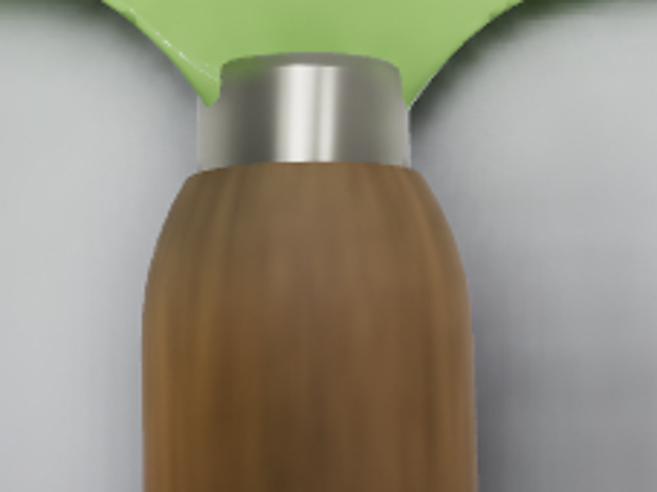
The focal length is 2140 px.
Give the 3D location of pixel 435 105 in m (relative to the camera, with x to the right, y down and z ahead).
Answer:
(0.008, -0.010, 0.152)

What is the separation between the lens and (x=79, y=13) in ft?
0.504

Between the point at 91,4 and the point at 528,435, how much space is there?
0.044m

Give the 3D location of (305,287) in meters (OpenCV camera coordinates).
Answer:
(-0.001, 0.003, 0.129)

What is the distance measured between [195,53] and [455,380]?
0.027 meters

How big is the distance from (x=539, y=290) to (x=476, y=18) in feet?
0.069

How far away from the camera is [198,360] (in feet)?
0.430

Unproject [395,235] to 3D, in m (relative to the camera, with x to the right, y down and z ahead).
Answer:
(0.004, -0.001, 0.132)

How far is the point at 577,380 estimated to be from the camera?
0.491 ft

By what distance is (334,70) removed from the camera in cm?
13.5

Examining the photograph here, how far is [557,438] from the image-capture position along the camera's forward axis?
0.149 metres

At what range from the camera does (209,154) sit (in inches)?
5.41

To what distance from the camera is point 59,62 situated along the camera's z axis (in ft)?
0.503

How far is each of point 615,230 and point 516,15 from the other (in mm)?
17

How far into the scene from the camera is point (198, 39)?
13.8cm

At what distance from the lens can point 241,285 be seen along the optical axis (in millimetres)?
130
